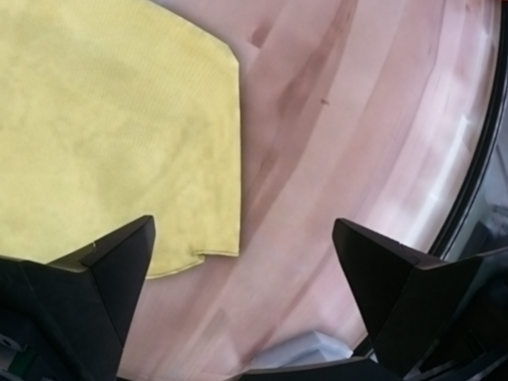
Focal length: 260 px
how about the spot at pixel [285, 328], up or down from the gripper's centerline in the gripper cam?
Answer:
down
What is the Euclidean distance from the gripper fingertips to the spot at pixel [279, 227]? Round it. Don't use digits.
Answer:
eight centimetres
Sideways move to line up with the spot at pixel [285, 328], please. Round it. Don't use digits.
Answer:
five centimetres right
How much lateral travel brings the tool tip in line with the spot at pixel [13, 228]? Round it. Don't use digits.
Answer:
sixteen centimetres left
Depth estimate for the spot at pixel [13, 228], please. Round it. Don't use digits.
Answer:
fourteen centimetres
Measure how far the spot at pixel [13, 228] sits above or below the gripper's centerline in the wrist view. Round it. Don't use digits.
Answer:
two centimetres down
